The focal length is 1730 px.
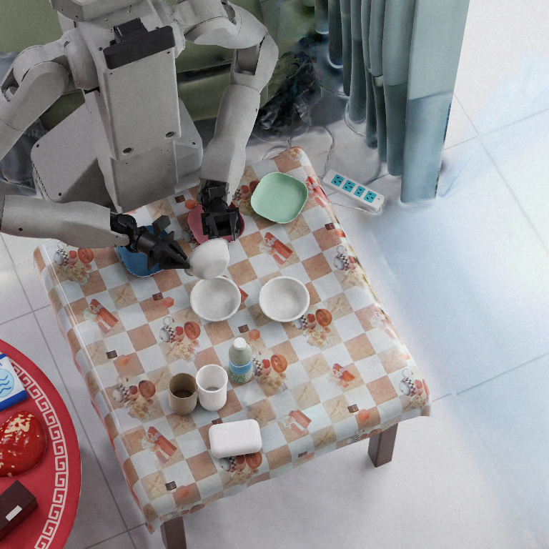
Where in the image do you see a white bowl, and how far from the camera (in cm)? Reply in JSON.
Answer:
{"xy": [275, 298], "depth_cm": 464.8}

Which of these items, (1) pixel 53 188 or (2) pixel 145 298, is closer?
(2) pixel 145 298

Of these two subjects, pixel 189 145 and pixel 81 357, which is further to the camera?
pixel 189 145

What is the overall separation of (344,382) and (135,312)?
1.942 feet

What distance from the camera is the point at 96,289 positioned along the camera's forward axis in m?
4.654

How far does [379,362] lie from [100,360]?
733 millimetres

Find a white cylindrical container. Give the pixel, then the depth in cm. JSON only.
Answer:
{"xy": [209, 387], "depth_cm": 452.7}

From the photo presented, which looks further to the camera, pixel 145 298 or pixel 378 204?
pixel 378 204

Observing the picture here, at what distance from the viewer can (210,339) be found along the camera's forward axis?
4.596 metres

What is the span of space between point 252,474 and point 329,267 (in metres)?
0.616

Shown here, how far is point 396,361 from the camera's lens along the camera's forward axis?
4.557 metres

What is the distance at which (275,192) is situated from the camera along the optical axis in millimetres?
4793

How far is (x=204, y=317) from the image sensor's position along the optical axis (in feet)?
15.007

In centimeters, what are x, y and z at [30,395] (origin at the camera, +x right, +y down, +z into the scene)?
(-66.7, 33.1, 473.6)

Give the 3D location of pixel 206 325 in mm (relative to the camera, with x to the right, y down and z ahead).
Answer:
(-180, 136, 4614)

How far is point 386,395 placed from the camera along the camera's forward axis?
4.513 metres

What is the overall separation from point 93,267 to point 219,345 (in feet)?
1.354

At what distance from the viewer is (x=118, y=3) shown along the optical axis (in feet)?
13.813

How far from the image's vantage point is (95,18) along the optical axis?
166.16 inches

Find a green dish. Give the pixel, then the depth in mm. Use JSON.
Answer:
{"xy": [286, 197], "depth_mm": 4784}
